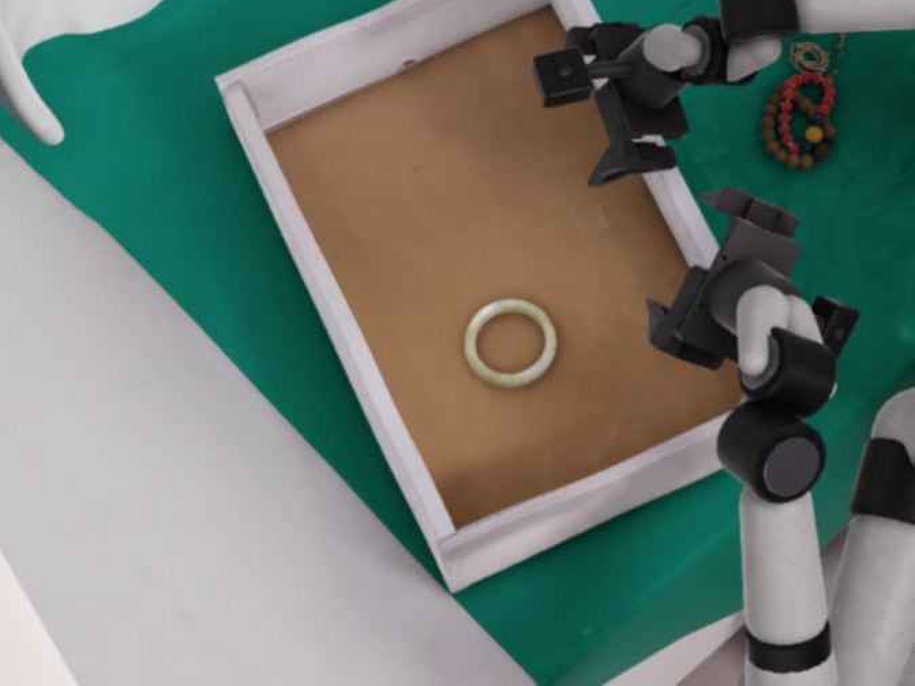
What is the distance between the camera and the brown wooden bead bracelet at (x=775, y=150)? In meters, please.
3.6
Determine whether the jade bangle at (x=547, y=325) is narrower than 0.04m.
no
